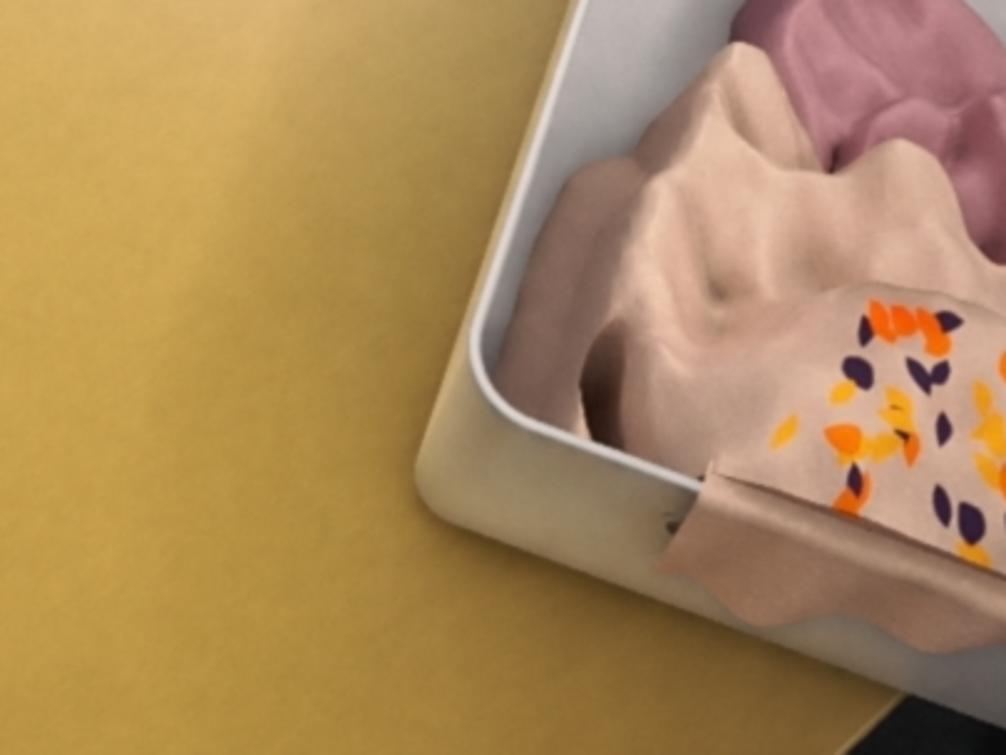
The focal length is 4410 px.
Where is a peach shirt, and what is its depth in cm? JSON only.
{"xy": [830, 428], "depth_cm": 157.9}
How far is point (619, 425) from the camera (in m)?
1.688
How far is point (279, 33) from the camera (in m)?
1.837
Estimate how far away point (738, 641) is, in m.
1.742
